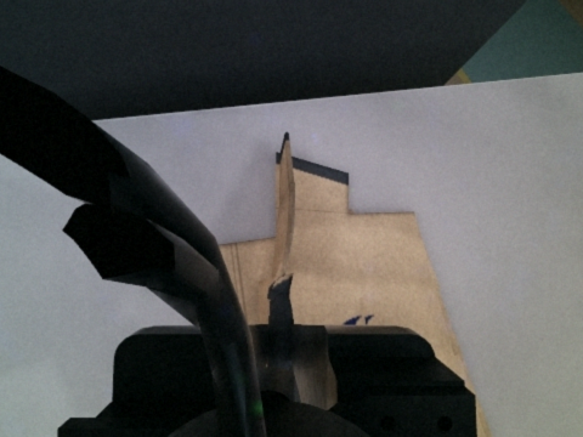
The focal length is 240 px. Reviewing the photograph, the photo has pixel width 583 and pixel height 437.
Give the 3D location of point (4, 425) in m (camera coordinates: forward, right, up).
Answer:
(0.149, -0.184, -0.132)

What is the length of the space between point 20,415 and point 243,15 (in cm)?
34.9

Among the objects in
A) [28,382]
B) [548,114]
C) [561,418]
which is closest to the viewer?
[28,382]

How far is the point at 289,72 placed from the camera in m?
0.308

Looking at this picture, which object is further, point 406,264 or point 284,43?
point 284,43

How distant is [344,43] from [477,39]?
0.278 metres

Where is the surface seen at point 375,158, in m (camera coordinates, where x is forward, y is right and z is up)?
(0.293, 0.100, 0.072)

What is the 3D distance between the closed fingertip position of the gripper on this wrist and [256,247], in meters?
0.092

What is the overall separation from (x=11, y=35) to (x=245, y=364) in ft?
0.935

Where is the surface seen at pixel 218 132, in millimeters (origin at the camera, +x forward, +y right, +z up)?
(253, -78, 90)

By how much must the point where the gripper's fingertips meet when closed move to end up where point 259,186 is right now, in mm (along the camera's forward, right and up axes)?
(105, -26, 97)

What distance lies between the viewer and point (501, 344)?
9.98 inches

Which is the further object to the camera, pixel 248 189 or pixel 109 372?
pixel 248 189

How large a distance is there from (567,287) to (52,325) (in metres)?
0.518

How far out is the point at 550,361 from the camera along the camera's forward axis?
0.857 feet

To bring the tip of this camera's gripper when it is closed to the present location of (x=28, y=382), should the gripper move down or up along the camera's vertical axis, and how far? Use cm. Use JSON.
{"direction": "down", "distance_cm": 4.7}

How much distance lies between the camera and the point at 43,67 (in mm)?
193

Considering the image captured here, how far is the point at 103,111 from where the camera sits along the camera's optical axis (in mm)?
250

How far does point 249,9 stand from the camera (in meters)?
0.219

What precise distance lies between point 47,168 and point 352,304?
0.758 feet

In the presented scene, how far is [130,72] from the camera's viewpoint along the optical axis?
226 millimetres

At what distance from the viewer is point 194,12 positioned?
204 millimetres

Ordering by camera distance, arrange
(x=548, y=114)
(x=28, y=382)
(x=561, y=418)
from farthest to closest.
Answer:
(x=548, y=114) > (x=561, y=418) > (x=28, y=382)

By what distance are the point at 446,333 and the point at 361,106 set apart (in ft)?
0.892

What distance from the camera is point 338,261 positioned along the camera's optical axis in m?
0.229

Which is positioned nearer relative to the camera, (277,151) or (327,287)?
(327,287)

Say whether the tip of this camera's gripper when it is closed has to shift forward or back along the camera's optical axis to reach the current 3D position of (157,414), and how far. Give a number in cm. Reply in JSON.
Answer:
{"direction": "back", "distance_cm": 8.1}
